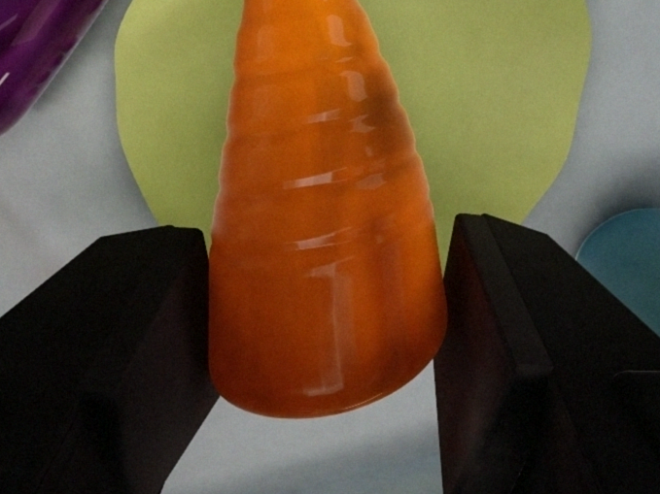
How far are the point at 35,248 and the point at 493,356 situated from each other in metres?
0.098

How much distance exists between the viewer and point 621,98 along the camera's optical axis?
0.123 m

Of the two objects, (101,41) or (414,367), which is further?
(101,41)

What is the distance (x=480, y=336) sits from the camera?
6.3 cm

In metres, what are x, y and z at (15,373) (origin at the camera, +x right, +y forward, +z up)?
(-0.027, 0.051, -0.011)

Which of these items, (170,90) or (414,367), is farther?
(170,90)

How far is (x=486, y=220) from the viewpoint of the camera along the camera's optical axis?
0.077 metres

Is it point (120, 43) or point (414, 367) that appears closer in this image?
point (414, 367)

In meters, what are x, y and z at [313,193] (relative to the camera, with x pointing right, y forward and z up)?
(-0.002, 0.060, 0.005)

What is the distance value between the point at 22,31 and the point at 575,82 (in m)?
0.092

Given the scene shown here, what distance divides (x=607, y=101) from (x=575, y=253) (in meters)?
0.035

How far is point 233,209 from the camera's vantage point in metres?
0.064

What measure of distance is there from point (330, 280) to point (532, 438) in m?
0.025

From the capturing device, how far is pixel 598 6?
11.4cm

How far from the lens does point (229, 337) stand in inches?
2.61

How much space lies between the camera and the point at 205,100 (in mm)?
106

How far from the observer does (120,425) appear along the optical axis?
5.3cm

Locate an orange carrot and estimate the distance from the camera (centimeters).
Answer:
[353,322], 6.2 centimeters
